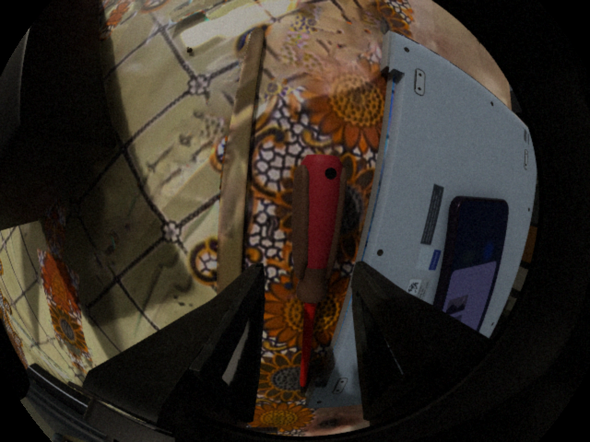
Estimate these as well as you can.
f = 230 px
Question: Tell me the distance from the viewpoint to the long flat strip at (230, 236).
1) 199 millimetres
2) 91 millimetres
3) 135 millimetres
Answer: 3

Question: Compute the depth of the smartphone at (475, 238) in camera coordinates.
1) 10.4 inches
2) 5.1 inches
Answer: 2

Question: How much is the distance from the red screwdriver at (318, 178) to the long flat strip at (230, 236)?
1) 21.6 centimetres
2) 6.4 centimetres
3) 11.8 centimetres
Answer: 2

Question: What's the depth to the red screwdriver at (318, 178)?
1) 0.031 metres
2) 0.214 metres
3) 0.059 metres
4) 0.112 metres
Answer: 4

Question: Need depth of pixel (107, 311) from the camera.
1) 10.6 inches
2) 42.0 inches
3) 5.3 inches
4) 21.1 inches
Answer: 3

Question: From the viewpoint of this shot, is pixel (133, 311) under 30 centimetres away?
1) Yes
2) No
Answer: 1

